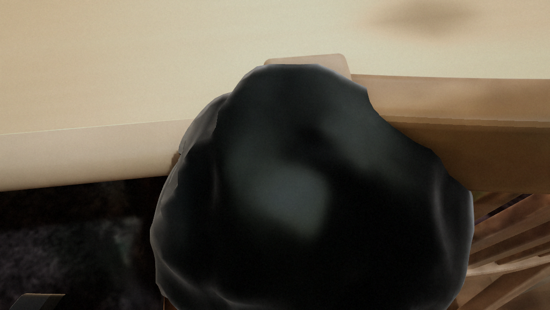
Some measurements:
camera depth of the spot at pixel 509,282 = 0.712 metres
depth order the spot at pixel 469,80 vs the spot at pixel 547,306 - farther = the spot at pixel 547,306
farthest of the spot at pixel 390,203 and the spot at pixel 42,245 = the spot at pixel 42,245
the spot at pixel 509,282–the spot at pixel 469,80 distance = 0.703 metres
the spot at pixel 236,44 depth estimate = 0.289 metres
